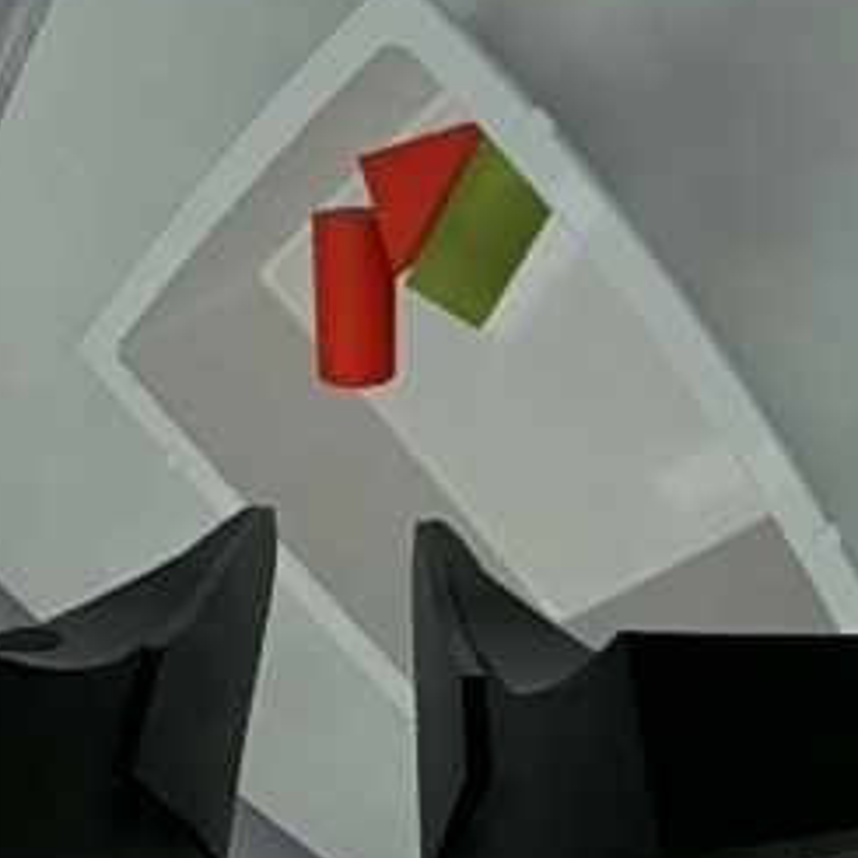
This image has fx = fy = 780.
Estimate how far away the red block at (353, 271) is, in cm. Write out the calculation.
True size ~ 5.3 cm
Opposite edges: (353, 207), (353, 388)
Apparent size = 388 - 207 = 181 px
Depth = focal length * true size / apparent size = 780 * 5.3 / 181 = 22.8 cm
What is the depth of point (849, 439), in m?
0.201
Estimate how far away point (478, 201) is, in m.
0.196
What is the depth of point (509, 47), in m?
0.185
